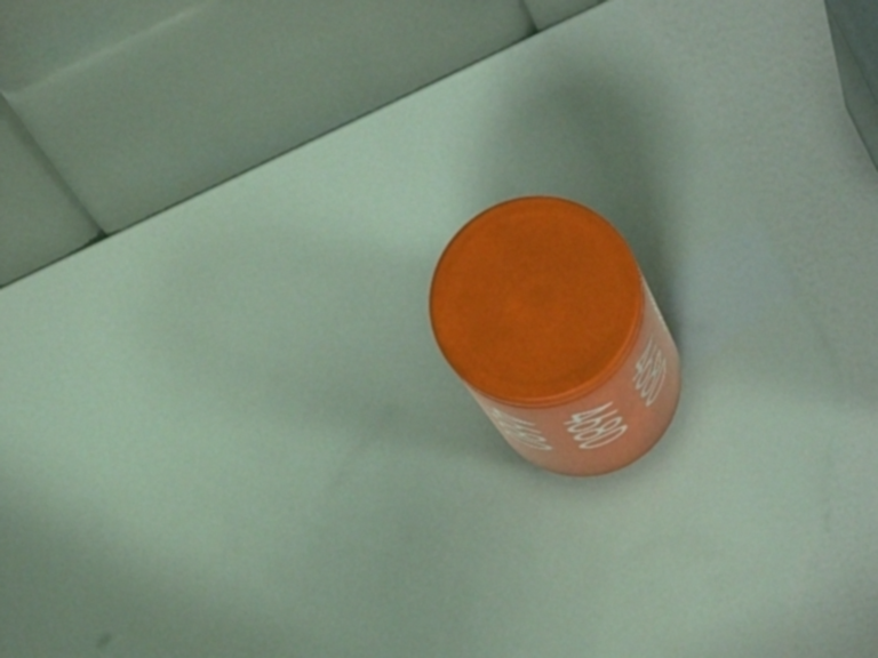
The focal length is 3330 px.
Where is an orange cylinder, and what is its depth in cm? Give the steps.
Pixel: (539, 301)
Opposite edges: (464, 384), (649, 291)
Apparent size = sqrt((649 - 464)^2 + (384 - 291)^2) = 207 px
True size ≈ 4.5 cm
Distance = focal length * true size / apparent size = 3330 * 4.5 / 207 = 72.4 cm
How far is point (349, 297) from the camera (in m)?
0.804
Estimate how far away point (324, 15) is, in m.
0.756
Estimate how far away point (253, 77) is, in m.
0.771
